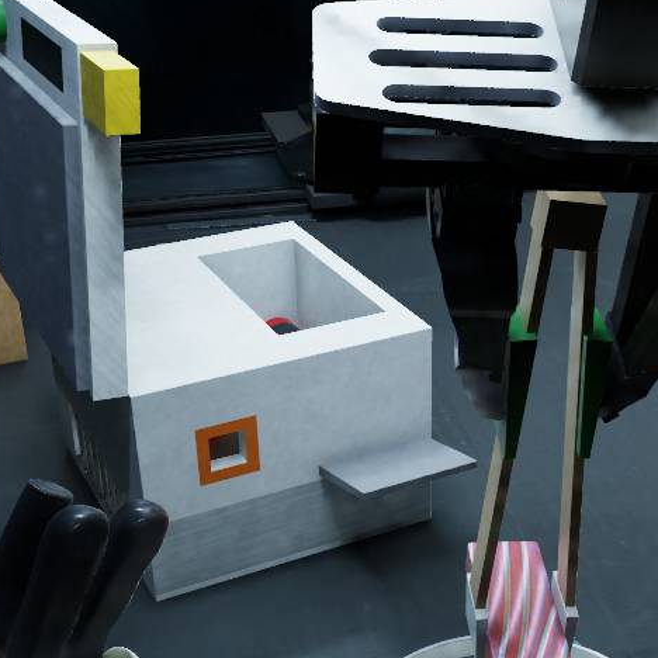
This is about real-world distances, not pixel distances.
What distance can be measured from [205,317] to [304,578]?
0.138 m

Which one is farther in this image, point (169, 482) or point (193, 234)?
point (193, 234)

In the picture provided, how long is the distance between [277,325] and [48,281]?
18.7 cm

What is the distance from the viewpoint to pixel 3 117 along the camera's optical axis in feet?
1.958

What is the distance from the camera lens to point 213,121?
4.238 feet

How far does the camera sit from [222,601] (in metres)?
0.593

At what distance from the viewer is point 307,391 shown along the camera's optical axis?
0.583 metres

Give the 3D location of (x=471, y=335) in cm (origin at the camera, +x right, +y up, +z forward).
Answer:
(3.8, -0.2, 32.8)

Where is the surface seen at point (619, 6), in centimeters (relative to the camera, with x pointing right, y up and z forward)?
(6.3, 7.0, 27.2)

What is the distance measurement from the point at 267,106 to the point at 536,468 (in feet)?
2.361

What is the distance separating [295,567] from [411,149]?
361mm

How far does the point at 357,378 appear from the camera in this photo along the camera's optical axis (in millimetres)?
593

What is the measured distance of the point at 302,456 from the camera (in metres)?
0.596

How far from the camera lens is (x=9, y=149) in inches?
23.45

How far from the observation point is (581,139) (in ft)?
0.897

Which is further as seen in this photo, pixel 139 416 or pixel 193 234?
pixel 193 234

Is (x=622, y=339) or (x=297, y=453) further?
(x=297, y=453)
